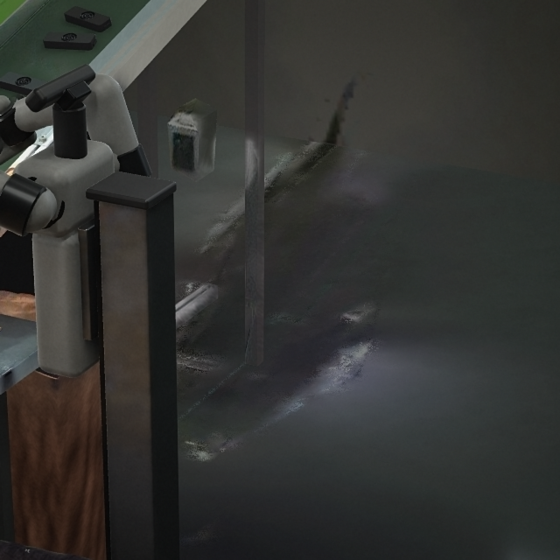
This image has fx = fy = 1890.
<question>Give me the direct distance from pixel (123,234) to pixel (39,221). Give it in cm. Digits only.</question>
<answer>16</answer>
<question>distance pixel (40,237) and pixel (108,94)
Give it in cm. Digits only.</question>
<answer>30</answer>
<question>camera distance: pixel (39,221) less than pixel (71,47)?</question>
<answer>Yes.</answer>
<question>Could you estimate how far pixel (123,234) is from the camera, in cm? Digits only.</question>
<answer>333</answer>
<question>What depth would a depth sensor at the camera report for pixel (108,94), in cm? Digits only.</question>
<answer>345</answer>
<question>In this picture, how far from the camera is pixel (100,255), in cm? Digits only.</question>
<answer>339</answer>
